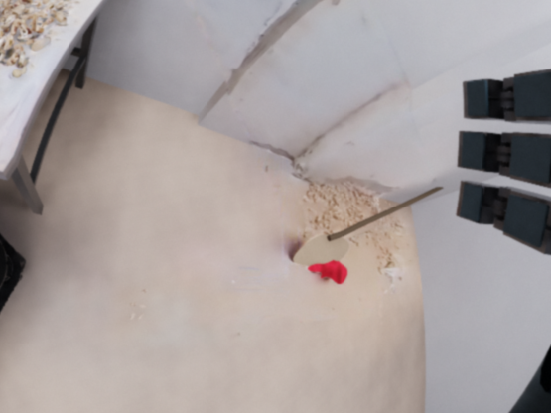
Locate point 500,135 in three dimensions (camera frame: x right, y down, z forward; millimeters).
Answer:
(138, -42, 128)

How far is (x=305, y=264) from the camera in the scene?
1.573 meters

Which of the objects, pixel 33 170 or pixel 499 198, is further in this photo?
pixel 33 170

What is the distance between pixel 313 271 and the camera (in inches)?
62.62

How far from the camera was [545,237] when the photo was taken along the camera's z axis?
9.0 centimetres

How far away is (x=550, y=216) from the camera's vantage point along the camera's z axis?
88 mm

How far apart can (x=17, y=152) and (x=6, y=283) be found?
600 millimetres

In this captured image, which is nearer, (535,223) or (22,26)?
(535,223)

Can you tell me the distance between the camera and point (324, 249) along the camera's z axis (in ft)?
5.507

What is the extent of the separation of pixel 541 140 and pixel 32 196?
41.06 inches

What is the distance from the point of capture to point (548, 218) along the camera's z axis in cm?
8.9

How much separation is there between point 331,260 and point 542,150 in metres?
1.665

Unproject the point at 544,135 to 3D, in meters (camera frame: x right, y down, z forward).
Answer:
(0.133, -0.033, 0.088)

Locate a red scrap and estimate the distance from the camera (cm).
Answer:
(339,273), 171.9 cm

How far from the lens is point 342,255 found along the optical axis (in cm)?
177.3

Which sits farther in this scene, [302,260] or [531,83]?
[302,260]

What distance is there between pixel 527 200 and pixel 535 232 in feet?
0.059

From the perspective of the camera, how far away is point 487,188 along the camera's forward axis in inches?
5.35
